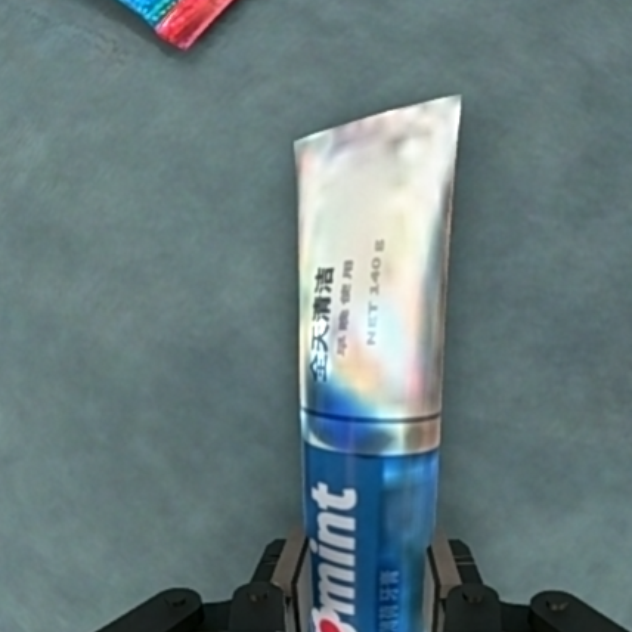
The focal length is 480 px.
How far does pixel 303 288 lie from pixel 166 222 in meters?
0.056

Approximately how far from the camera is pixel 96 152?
0.511ft

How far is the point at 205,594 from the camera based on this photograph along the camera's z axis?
6.00 inches

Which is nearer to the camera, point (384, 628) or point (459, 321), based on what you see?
point (384, 628)

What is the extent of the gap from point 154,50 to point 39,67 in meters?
0.057

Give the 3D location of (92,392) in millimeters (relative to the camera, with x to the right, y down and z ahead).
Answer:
(-81, 25, 156)

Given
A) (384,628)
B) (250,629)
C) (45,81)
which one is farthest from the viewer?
(45,81)

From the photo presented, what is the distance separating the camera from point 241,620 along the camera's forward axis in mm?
84

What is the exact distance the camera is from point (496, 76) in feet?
0.455

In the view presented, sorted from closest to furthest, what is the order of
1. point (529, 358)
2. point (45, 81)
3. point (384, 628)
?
point (384, 628), point (529, 358), point (45, 81)

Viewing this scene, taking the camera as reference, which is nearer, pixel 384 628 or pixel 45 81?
pixel 384 628

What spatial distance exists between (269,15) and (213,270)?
9.4cm

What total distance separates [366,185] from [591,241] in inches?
3.05

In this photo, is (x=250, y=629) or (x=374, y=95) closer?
(x=250, y=629)

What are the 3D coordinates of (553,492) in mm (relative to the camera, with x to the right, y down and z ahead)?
(79, 59, 137)

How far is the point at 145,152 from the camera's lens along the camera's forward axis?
153 millimetres

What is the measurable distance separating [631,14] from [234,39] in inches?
5.97

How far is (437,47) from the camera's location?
14.1cm

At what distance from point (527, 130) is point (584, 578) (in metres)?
0.161

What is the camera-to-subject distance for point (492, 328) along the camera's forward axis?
0.459 ft

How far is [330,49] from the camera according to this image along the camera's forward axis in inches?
5.72

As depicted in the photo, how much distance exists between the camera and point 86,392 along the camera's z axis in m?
0.157

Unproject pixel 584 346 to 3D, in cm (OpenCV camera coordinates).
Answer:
(8.6, 0.9, 13.6)
